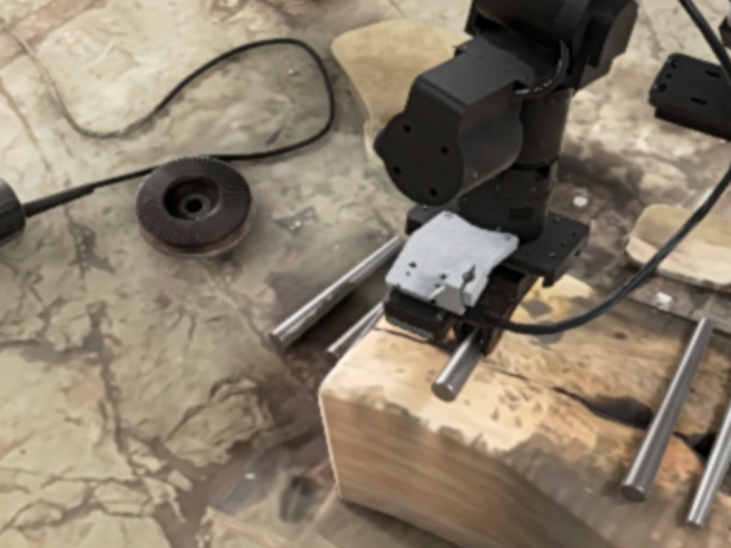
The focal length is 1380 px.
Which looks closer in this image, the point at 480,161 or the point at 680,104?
the point at 480,161

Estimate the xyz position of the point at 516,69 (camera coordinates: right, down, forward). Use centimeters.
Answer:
(8.4, -11.3, 76.9)

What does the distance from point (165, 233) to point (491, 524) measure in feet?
1.310

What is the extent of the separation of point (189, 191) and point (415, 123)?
518 mm

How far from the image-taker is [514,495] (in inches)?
36.68

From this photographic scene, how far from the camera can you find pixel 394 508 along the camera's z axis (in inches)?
40.64

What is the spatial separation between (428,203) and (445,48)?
62.1 cm

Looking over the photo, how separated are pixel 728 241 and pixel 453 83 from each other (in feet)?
1.680

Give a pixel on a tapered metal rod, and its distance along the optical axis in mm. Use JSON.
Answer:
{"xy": [470, 358], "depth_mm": 907}

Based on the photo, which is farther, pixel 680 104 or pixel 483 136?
pixel 680 104

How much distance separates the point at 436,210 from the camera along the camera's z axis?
2.872 ft

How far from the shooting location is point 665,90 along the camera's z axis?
4.234 feet

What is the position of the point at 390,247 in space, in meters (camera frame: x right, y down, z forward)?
(0.021, -0.023, 1.192)

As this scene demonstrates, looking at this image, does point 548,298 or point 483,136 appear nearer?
point 483,136

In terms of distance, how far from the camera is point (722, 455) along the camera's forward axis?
2.927 feet

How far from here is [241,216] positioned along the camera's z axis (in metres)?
1.205

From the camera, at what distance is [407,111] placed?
75.3 centimetres

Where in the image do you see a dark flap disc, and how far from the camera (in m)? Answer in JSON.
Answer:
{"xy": [218, 220], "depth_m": 1.200}

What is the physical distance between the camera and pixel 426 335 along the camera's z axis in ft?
2.699
